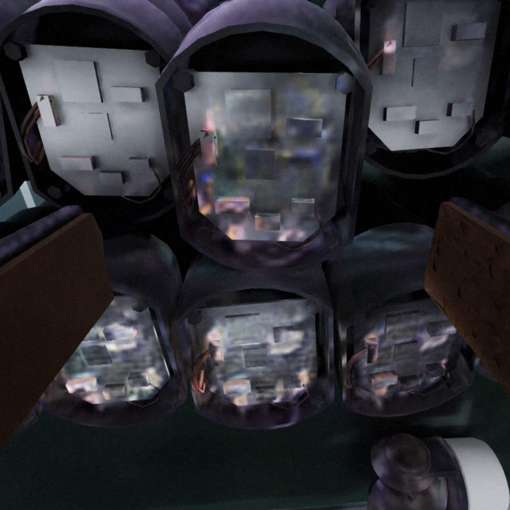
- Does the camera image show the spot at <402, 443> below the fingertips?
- Yes.
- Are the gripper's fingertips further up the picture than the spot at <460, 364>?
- Yes.
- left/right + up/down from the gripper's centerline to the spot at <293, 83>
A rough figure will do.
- Adjust 1 centimeter to the right and 4 centimeters up.
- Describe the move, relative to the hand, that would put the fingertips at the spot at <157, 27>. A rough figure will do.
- Go 4 centimeters to the left, 6 centimeters up and 7 centimeters forward.
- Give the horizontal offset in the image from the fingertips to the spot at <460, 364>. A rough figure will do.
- 9 centimeters to the right, more or less.
